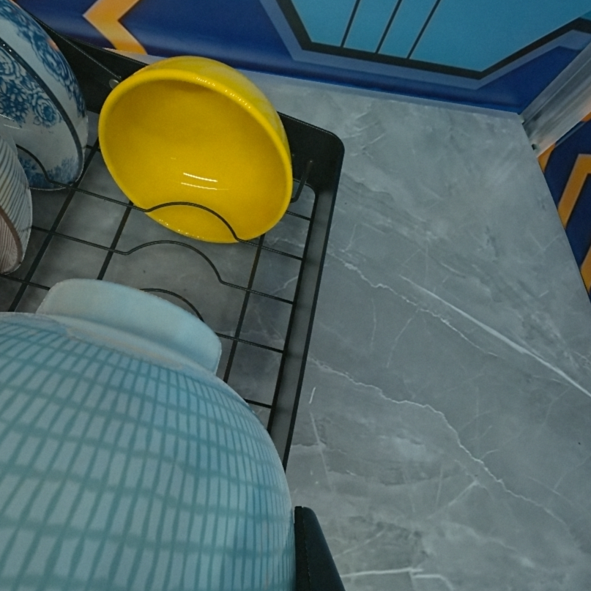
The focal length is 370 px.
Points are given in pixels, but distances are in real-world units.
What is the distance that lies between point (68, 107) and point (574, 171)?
0.512 meters

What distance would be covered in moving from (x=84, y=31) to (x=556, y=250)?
1.585 feet

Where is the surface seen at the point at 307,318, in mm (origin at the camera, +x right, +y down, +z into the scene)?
(6, 13, 199)

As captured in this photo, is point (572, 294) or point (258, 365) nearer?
point (258, 365)

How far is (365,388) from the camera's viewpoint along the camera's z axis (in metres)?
0.263

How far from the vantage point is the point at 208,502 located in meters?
0.051

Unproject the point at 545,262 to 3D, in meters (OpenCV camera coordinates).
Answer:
(0.233, -0.029, 0.362)

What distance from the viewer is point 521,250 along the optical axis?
359 millimetres

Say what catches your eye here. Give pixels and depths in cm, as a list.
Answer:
- yellow bowl [198,138]: 25.3 cm
- black dish rack [314,171]: 28.2 cm

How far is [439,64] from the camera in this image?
0.417 m

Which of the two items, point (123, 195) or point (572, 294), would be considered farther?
point (572, 294)

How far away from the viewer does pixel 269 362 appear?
0.252m

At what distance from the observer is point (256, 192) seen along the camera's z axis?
10.28 inches

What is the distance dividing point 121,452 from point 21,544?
1.4 cm

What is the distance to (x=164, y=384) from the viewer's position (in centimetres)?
6.0

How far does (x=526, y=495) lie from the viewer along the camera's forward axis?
0.865 ft

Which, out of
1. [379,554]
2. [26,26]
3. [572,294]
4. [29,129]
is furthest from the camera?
[572,294]

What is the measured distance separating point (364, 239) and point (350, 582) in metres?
0.245
